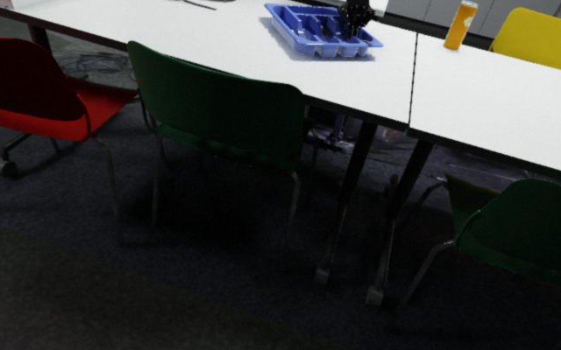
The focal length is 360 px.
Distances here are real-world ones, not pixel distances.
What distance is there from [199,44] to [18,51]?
0.407 meters

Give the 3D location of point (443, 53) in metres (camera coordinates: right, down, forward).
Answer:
(0.571, -0.423, 1.240)

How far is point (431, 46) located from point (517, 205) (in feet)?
2.468

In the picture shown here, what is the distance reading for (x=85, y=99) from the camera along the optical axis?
1.256 m

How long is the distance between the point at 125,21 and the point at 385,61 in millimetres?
769

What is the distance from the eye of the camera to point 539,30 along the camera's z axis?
196.4 centimetres

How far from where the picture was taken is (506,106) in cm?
98.2

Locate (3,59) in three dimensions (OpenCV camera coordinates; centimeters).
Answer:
(-63.0, -26.5, 85.9)

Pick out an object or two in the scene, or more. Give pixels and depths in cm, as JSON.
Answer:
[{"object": "green chair", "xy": [244, 120], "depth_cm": 92.6}, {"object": "blue tray", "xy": [301, 20], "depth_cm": 114.6}, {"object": "red chair", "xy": [53, 96], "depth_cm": 95.8}, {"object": "orange can", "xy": [463, 23], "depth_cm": 121.2}]

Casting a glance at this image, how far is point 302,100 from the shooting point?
0.859m

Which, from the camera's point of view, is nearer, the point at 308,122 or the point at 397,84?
the point at 397,84

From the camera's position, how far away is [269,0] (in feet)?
4.675

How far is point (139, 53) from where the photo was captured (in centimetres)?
90.0

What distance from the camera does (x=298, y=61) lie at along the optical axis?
1011 millimetres

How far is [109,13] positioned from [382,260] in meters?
1.181

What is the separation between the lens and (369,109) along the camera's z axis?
854 mm

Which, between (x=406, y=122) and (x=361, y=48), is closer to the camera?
(x=406, y=122)

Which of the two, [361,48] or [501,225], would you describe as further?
[361,48]
